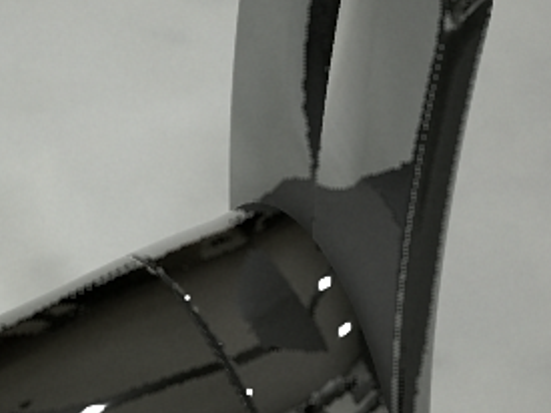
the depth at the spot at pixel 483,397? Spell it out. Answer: Three hundred twenty-nine millimetres
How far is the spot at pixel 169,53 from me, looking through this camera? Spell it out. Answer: Three hundred seventy-three millimetres
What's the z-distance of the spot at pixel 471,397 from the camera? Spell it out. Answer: Three hundred twenty-nine millimetres
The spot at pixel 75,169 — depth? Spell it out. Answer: Three hundred fifty-eight millimetres
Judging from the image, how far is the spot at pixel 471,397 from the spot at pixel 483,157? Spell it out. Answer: Forty-four millimetres
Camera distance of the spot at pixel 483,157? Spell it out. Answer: Three hundred fifty-seven millimetres
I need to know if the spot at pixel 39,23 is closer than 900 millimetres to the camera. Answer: Yes
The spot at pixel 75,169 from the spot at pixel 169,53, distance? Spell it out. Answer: Twenty-seven millimetres
